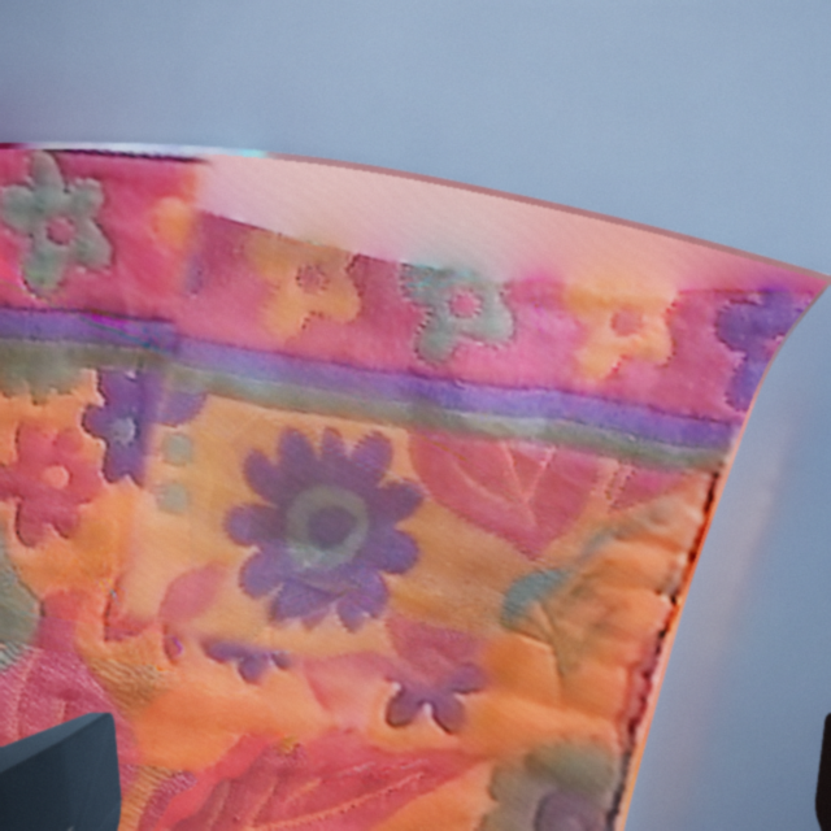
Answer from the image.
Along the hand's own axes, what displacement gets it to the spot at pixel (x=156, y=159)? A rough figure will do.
Roughly 7 cm left, 7 cm up and 14 cm forward.
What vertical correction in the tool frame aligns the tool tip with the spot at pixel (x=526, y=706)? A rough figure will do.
In the gripper's own frame, the vertical correction needed to align with the spot at pixel (x=526, y=706) is 8 cm down.
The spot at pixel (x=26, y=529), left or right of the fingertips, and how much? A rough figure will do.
11 cm left or so.
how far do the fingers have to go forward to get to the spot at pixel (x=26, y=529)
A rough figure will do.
14 cm or so.
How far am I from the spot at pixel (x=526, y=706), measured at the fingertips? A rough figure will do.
Around 16 cm to the spot at pixel (x=526, y=706).
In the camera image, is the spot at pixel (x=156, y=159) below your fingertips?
No.
